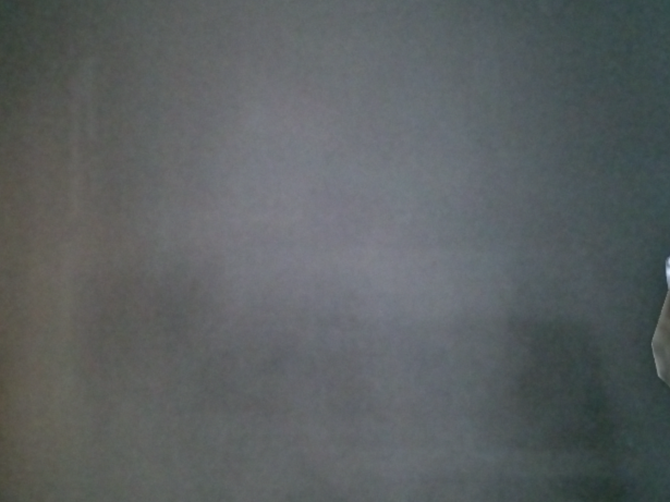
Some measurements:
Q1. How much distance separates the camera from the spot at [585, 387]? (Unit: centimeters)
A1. Close to 10.9 cm.

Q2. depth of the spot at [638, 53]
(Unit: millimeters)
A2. Roughly 112 mm.

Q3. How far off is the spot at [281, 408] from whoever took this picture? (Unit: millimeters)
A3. The camera is 110 mm from the spot at [281, 408].

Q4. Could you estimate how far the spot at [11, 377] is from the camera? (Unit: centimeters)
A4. Roughly 11.1 cm.

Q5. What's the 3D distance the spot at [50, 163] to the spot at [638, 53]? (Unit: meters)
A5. That's roughly 0.073 m.

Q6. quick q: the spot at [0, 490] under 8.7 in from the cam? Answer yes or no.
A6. yes

